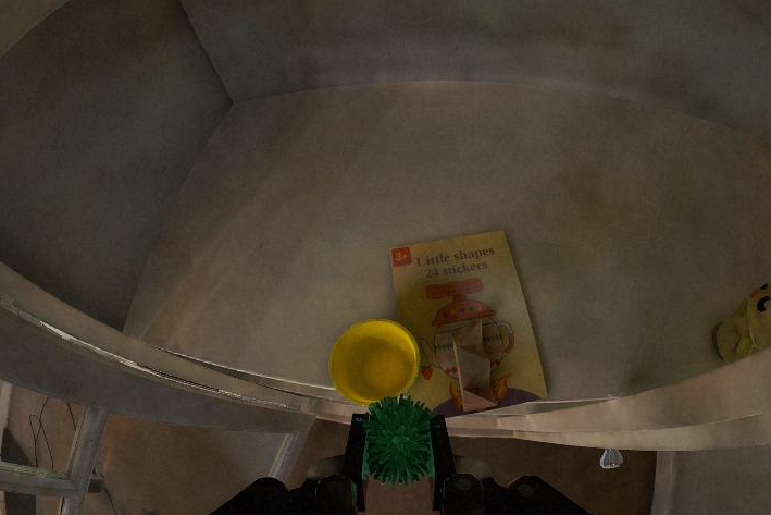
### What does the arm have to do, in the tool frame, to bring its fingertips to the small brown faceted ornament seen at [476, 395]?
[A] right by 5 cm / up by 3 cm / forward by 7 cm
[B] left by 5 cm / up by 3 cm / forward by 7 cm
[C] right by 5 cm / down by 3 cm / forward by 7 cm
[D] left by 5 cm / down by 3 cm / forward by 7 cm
[C] right by 5 cm / down by 3 cm / forward by 7 cm

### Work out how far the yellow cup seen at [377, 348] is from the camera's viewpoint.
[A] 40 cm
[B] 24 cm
[B] 24 cm

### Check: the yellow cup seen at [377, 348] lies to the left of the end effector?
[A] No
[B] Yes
[B] Yes

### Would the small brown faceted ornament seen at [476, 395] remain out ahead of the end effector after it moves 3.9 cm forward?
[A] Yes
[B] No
[A] Yes

